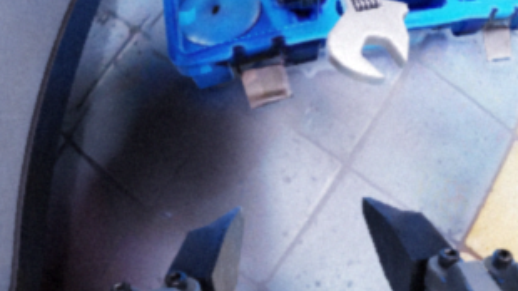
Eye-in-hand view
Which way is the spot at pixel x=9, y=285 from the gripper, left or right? left
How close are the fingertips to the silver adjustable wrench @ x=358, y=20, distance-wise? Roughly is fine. 14cm
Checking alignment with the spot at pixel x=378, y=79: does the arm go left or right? right
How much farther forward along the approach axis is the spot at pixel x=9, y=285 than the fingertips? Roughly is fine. 7cm
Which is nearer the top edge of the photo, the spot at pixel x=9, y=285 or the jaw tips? the jaw tips
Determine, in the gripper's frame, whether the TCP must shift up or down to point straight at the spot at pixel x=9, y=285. down
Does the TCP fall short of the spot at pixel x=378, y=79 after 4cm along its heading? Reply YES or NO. YES
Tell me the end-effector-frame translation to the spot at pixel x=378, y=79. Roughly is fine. right by 5cm / up by 5cm / forward by 8cm
